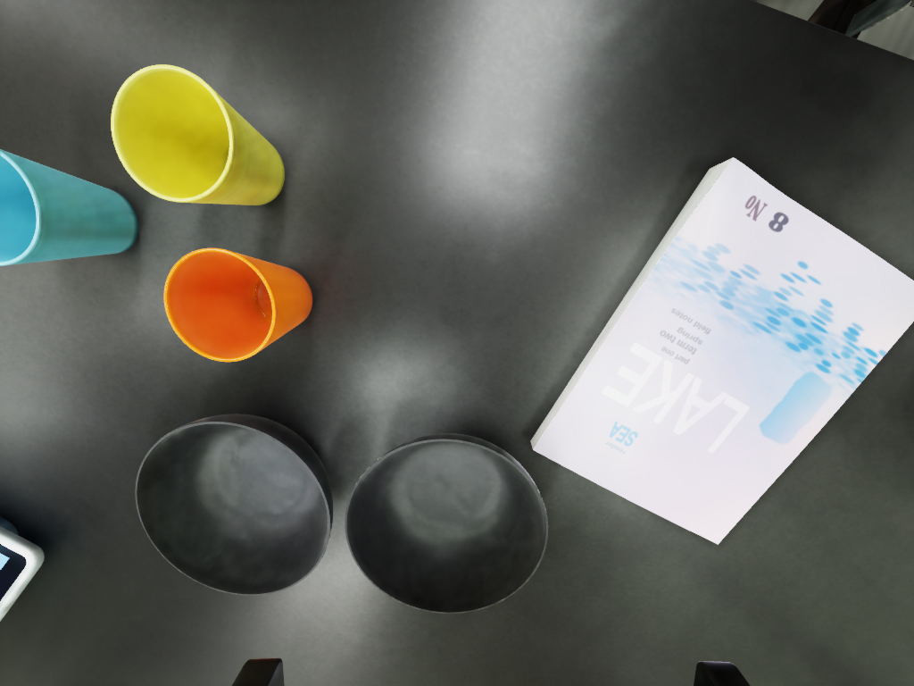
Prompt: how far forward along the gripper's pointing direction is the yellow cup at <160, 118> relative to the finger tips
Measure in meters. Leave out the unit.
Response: 0.188

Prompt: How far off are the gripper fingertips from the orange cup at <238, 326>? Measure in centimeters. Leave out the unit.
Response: 29.0

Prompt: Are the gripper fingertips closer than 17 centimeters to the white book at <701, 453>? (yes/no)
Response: No

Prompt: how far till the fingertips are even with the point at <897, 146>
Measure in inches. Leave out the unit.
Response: 8.7

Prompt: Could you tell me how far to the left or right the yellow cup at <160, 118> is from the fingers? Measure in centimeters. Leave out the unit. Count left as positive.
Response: 21.0

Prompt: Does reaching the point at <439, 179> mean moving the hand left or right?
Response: left

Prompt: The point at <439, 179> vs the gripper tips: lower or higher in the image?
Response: Higher

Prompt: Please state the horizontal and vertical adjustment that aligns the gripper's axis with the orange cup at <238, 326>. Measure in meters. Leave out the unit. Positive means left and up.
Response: (0.188, 0.051)

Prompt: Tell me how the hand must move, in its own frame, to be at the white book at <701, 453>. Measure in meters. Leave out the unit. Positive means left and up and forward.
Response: (-0.213, -0.064, 0.220)

